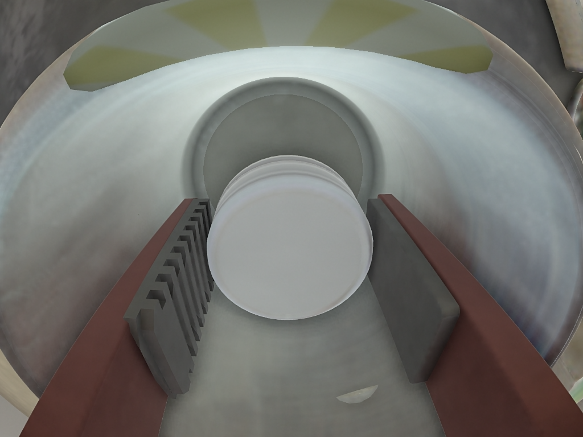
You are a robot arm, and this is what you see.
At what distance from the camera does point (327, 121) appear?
9.9 cm
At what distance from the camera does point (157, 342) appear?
3.5 cm
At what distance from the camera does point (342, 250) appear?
6.6 cm
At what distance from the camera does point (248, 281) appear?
6.9 cm
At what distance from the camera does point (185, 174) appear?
10.0 cm
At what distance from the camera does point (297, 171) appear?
6.3 cm
